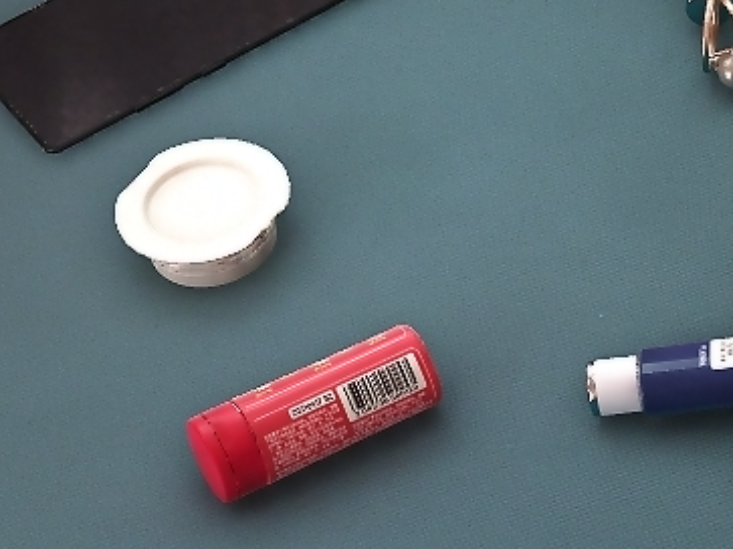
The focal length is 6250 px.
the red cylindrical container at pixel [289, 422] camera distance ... 2.3 m
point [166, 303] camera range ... 2.4 m
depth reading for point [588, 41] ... 2.5 m
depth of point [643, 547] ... 2.3 m
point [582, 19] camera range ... 2.5 m
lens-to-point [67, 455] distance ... 2.3 m
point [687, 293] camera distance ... 2.3 m
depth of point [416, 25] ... 2.5 m
